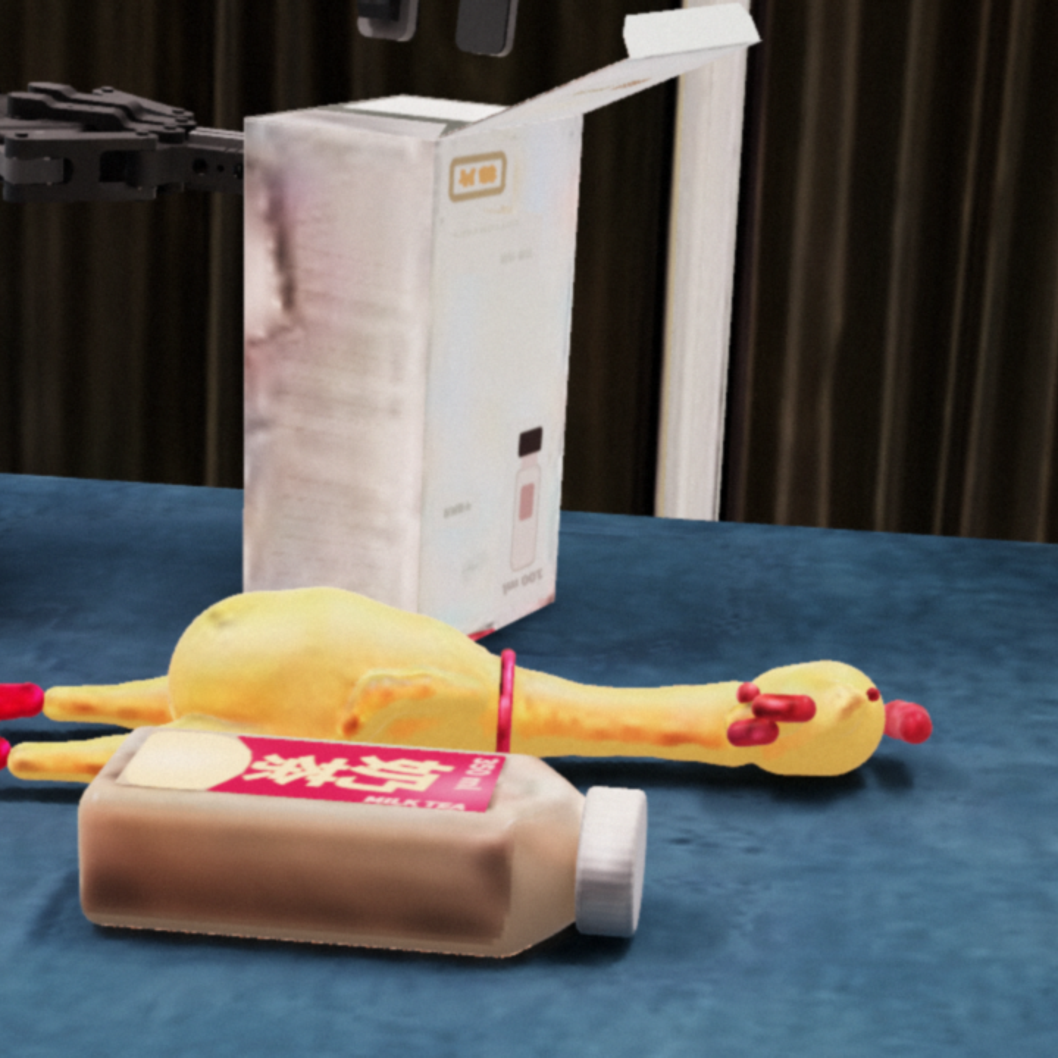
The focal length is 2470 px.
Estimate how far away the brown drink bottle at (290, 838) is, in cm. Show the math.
Physical size ≈ 14.3 cm
Endpoints: (77, 822), (577, 861)
Size in pixels = √((577 − 77)² + (861 − 822)²) = 502 px
Depth = focal length × physical size / size in pixels = 2470 × 14.3 / 502 = 70.4 cm
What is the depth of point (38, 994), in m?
0.69
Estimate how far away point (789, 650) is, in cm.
97.9
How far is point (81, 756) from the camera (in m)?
0.81
